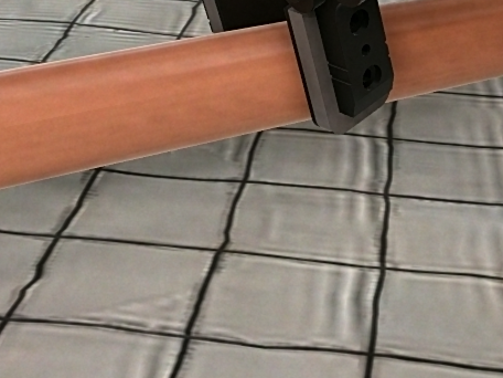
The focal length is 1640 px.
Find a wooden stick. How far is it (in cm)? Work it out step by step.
Pixel: (57, 124)
Edges: (63, 59), (87, 170)
Size in the image = √((87 − 63)² + (170 − 59)²) = 114 px
True size ≈ 2.6 cm
Depth = focal length × true size ÷ size in the image = 1640 × 2.6 ÷ 114 = 37.4 cm
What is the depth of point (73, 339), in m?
0.34
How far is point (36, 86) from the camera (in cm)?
36.5
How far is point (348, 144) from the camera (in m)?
0.46
